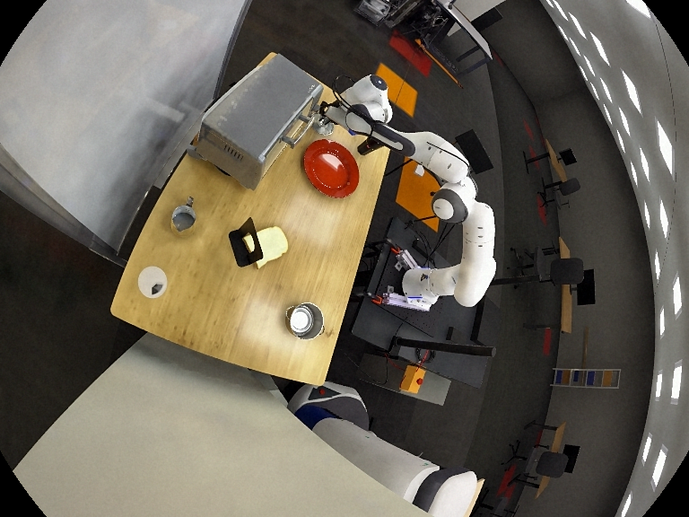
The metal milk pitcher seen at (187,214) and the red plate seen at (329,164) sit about 58.0 cm from each other.
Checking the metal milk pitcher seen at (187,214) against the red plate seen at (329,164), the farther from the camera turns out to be the red plate.
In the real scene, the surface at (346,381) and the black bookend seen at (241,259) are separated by 141.6 cm, point to point.
